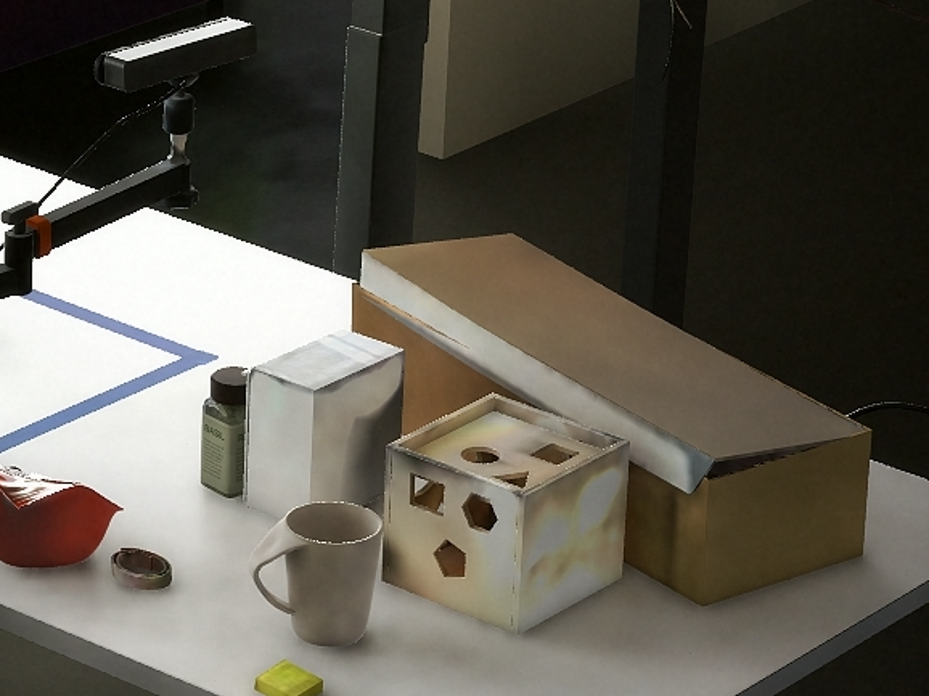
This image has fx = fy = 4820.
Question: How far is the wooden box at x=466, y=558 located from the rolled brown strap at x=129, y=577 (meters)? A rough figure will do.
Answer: The distance is about 0.3 meters.

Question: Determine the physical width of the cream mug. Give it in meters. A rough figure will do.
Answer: Something like 0.1 meters.

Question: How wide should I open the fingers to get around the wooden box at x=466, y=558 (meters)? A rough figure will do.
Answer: Just about 0.2 meters.

